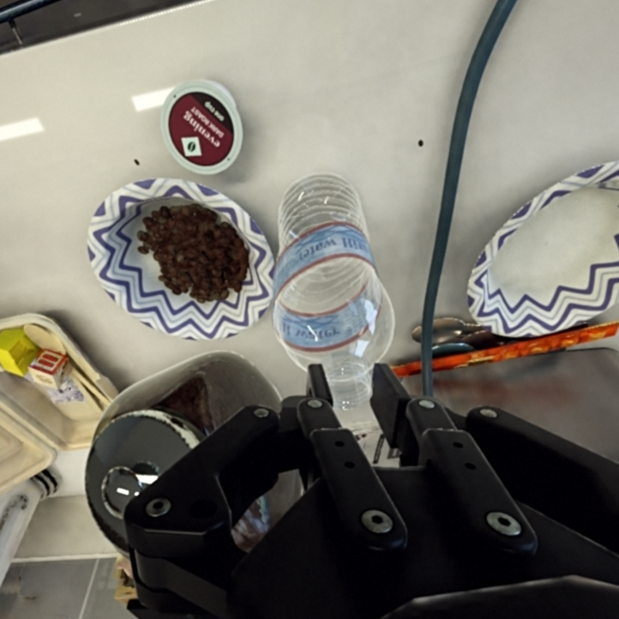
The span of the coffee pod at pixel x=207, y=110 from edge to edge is 1.9 inches.
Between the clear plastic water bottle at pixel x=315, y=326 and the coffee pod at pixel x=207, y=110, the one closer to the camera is the clear plastic water bottle.
